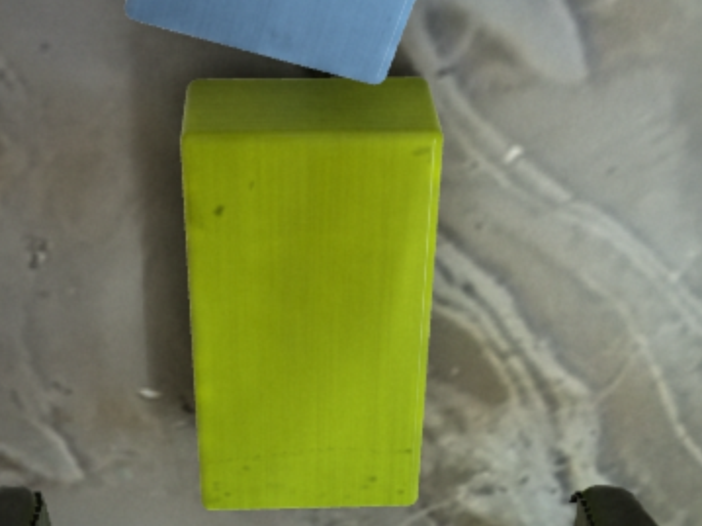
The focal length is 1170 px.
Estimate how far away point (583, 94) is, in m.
0.145
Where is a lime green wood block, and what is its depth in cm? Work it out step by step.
Position in the image: (335, 200)
Endpoints: (190, 294), (432, 292)
Size in the image = √((432 − 190)² + (294 − 292)²) = 242 px
Real size ≈ 2.9 cm
Distance from the camera = focal length × real size ÷ size in the image = 1170 × 2.9 ÷ 242 = 14.0 cm
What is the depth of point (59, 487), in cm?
17.5
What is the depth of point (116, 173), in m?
0.148
